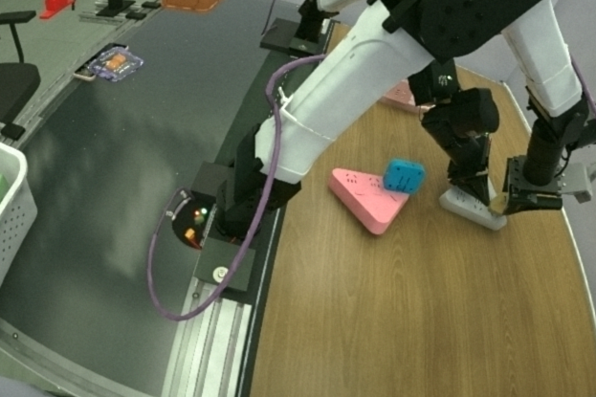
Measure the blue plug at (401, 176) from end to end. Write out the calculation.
Actual size ≈ 6.7 cm
Edge pixels: (384, 173), (421, 181)
Apparent size = √((421 − 384)² + (181 − 173)²) = 38 px
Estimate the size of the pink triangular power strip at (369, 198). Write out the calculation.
Actual size ≈ 13.0 cm
Edge pixels: (332, 171), (394, 216)
Apparent size = √((394 − 332)² + (216 − 171)²) = 77 px
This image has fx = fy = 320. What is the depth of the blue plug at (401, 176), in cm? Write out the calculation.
Depth = focal length × actual size ÷ apparent size = 320 × 6.7 ÷ 38 = 56.4 cm
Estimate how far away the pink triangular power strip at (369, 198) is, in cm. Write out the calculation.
Depth = focal length × actual size ÷ apparent size = 320 × 13.0 ÷ 77 = 54.0 cm
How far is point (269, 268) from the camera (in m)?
0.445
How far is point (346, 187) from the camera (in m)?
0.522
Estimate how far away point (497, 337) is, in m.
0.457
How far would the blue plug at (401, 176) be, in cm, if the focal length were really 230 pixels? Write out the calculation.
Depth = focal length × actual size ÷ apparent size = 230 × 6.7 ÷ 38 = 40.6 cm
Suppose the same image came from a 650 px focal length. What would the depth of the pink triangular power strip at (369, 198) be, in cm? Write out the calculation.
Depth = focal length × actual size ÷ apparent size = 650 × 13.0 ÷ 77 = 109.7 cm
